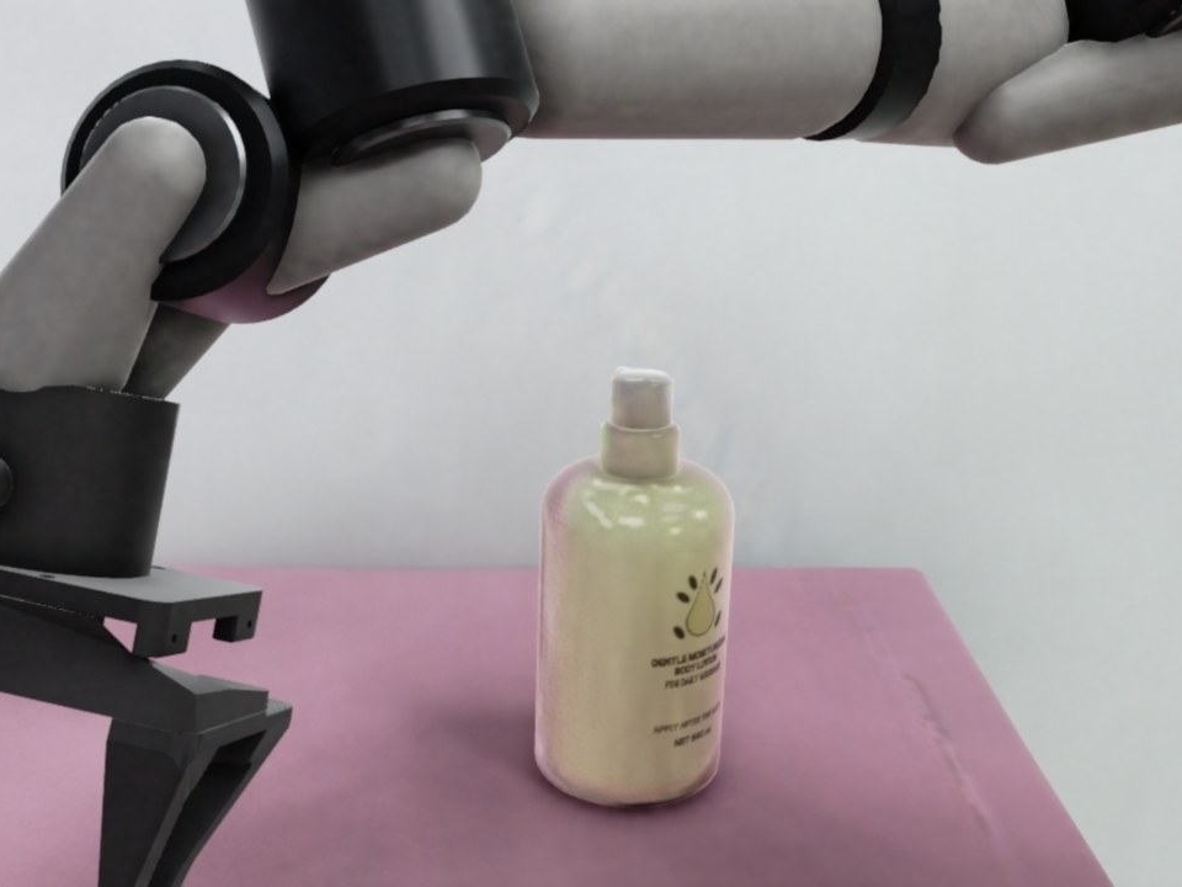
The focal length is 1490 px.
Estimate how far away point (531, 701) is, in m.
0.705
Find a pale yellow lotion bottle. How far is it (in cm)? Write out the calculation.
Location: (634, 642)
Edge pixels: (619, 806), (646, 369)
Apparent size = √((646 - 619)² + (806 - 369)²) = 438 px
Physical size ≈ 18.0 cm
Distance = focal length × physical size / apparent size = 1490 × 18.0 / 438 = 61.2 cm
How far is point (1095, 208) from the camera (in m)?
0.819
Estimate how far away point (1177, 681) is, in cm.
90.7
